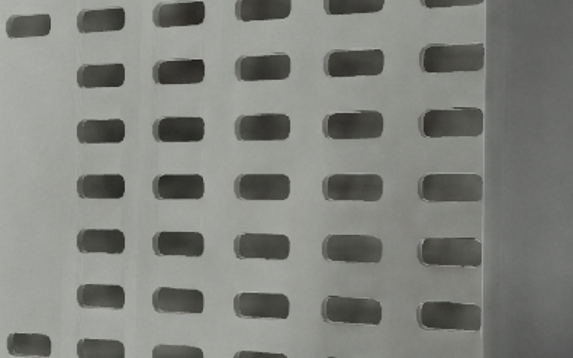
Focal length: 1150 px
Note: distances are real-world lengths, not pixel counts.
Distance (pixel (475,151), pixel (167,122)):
9.2 cm.
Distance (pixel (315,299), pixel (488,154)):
11.9 cm.
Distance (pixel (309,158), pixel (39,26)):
9.6 cm.
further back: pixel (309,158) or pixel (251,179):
Pixel (251,179).
